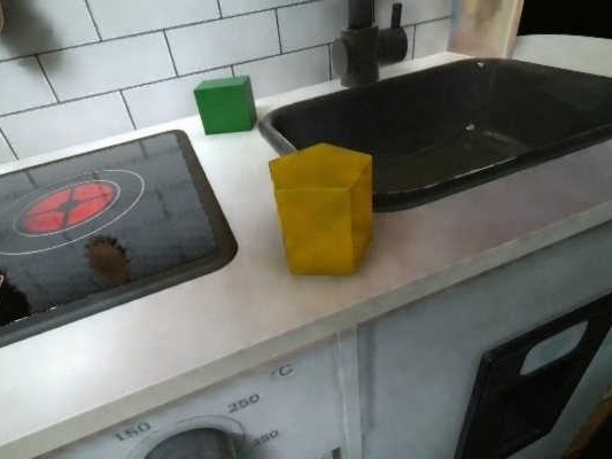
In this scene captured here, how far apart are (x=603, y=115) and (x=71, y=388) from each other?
1.162ft

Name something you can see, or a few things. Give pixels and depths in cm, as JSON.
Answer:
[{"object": "tap lever", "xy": [400, 32], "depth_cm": 33.9}, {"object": "green block", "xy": [227, 109], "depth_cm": 28.2}, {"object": "yellow block", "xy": [339, 202], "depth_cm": 12.8}]

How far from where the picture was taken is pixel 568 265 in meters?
0.206

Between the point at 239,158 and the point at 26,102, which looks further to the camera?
the point at 26,102

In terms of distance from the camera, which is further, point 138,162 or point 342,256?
point 138,162

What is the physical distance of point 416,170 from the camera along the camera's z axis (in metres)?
0.336

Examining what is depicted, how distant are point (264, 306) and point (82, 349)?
6.9cm

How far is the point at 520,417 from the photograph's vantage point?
0.349 m

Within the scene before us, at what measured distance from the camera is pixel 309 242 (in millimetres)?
141

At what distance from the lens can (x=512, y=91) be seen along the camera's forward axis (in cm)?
33.4

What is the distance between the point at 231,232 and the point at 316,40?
25.4cm

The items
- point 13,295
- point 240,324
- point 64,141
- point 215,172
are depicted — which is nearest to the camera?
point 240,324

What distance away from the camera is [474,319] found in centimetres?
19.6

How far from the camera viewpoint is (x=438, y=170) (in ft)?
1.089

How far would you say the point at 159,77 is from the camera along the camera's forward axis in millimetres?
314

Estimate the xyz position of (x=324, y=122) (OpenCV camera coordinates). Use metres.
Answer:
(0.015, -0.094, 0.326)

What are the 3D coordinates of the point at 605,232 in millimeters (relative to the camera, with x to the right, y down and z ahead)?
(156, 2, 202)

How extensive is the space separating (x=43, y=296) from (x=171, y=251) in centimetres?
5.6
